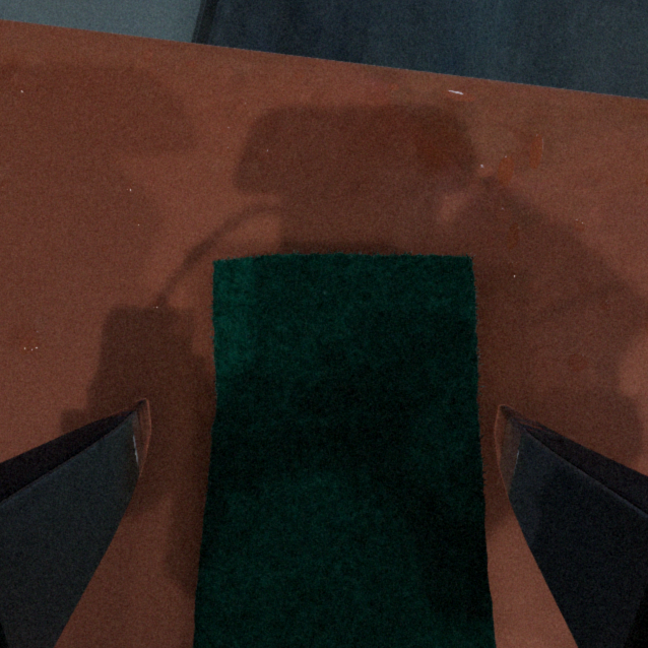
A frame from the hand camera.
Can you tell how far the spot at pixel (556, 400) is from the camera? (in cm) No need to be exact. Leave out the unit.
13
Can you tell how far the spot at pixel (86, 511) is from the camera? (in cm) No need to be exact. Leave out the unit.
8
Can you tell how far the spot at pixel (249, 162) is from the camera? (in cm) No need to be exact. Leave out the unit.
15
